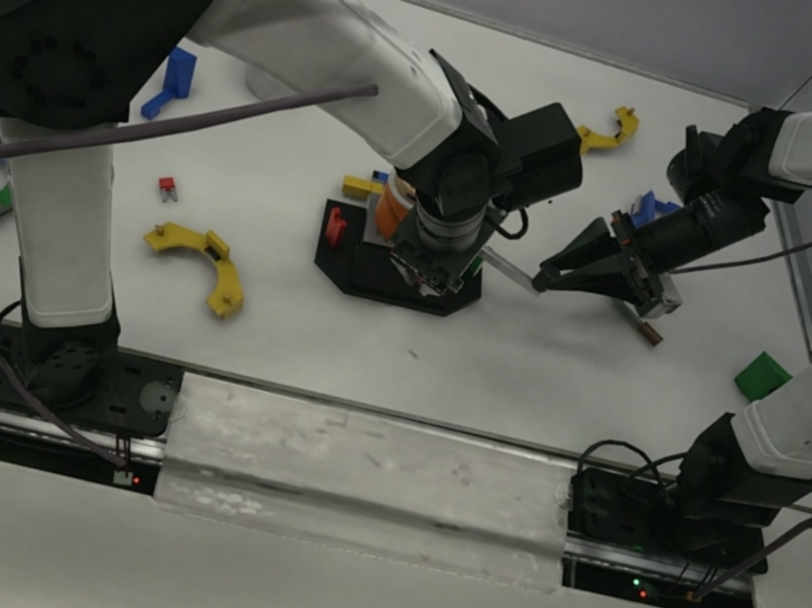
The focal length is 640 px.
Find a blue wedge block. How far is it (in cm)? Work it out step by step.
Location: (183, 78)
Opposite edges: (157, 115), (190, 53)
Size in the image = √((190 - 157)² + (115 - 53)²) = 70 px
True size ≈ 8.5 cm
Depth = focal length · true size / size in the image = 640 · 8.5 / 70 = 77.7 cm
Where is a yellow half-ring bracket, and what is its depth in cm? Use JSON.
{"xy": [223, 298], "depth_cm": 65.8}
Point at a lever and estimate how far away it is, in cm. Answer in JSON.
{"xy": [538, 287], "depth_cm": 69.4}
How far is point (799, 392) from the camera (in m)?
0.50
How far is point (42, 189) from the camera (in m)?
0.35
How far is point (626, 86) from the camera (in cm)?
104.8
